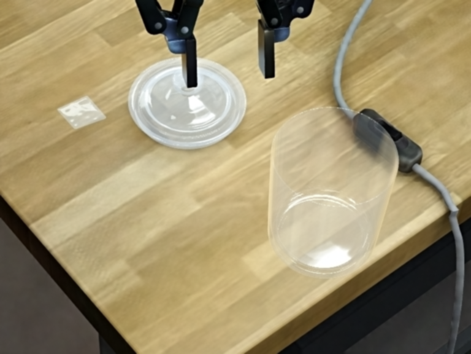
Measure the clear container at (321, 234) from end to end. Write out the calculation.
Physical size ≈ 12.2 cm
Edge pixels: (328, 278), (337, 107)
Size in pixels = √((337 − 328)² + (278 − 107)²) = 171 px
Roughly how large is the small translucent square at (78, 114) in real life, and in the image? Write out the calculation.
Physical size ≈ 2.7 cm
Edge pixels: (66, 120), (96, 106)
Size in pixels = √((96 − 66)² + (120 − 106)²) = 33 px
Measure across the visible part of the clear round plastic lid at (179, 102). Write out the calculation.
Physical size ≈ 9.3 cm
Edge pixels: (128, 102), (246, 102)
Size in pixels = 246 − 128 = 118 px
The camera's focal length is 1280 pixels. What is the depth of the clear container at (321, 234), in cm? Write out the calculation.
Depth = focal length × physical size ÷ size in pixels = 1280 × 12.2 ÷ 171 = 91.3 cm
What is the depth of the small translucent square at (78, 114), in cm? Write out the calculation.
Depth = focal length × physical size ÷ size in pixels = 1280 × 2.7 ÷ 33 = 104.7 cm
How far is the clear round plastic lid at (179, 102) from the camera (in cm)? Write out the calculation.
Depth = focal length × physical size ÷ size in pixels = 1280 × 9.3 ÷ 118 = 100.9 cm
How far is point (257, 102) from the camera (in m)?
1.027
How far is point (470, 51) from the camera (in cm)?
107.2
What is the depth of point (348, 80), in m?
1.046
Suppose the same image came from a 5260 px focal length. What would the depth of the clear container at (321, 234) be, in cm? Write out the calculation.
Depth = focal length × physical size ÷ size in pixels = 5260 × 12.2 ÷ 171 = 375.3 cm
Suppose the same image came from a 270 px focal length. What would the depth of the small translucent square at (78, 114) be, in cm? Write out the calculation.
Depth = focal length × physical size ÷ size in pixels = 270 × 2.7 ÷ 33 = 22.1 cm
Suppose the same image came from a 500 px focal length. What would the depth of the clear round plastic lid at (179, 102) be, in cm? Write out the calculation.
Depth = focal length × physical size ÷ size in pixels = 500 × 9.3 ÷ 118 = 39.4 cm
